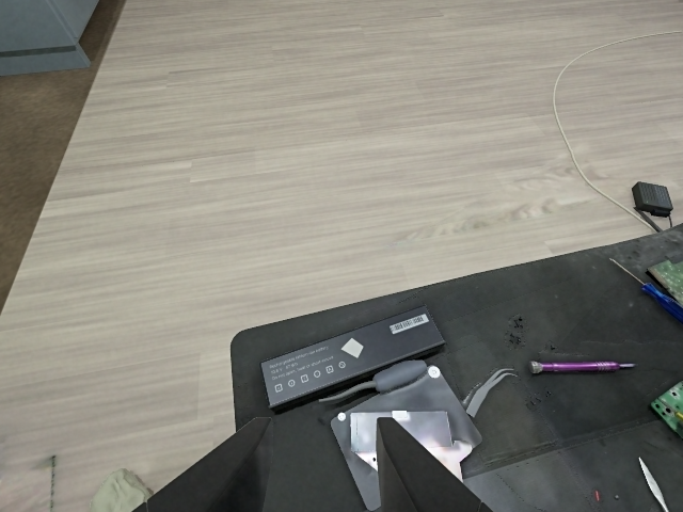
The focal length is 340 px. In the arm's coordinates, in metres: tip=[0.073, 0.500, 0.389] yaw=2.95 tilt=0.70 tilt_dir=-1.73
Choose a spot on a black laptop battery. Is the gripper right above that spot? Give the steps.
Black laptop battery: pixel (377, 342)
Spot straight below the gripper: (345, 467)
Error right in the image ≈ 0.037 m
Error up in the image ≈ 0.118 m
Image right, in the arm's axes = (cos(yaw), sin(yaw)) = (cos(2.95), sin(2.95)) = (-0.982, 0.190)
Image up, in the arm's axes = (-sin(yaw), cos(yaw)) = (-0.190, -0.982)
Move = error right * image right + error up * image up = 0.037 * (-0.982, 0.190) + 0.118 * (-0.190, -0.982) = (-0.059, -0.109) m
New position = tip + move = (0.073, 0.500) + (-0.059, -0.109) = (0.014, 0.391) m
Length of the move = sqrt((-0.059)^2 + (-0.109)^2) = 0.124 m
Lined up (within 0.02 m)? 0.124 >= 0.02, so no
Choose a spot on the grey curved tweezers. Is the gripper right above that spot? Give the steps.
Grey curved tweezers: pixel (488, 385)
Spot straight below the gripper: (345, 467)
Error right in the image ≈ 0.158 m
Error up in the image ≈ 0.075 m
Image right, in the arm's axes = (cos(yaw), sin(yaw)) = (cos(2.95), sin(2.95)) = (-0.982, 0.190)
Image up, in the arm's axes = (-sin(yaw), cos(yaw)) = (-0.190, -0.982)
Move = error right * image right + error up * image up = 0.158 * (-0.982, 0.190) + 0.075 * (-0.190, -0.982) = (-0.169, -0.044) m
New position = tip + move = (0.073, 0.500) + (-0.169, -0.044) = (-0.096, 0.456) m
Length of the move = sqrt((-0.169)^2 + (-0.044)^2) = 0.175 m
Lined up (within 0.02 m)? 0.175 >= 0.02, so no
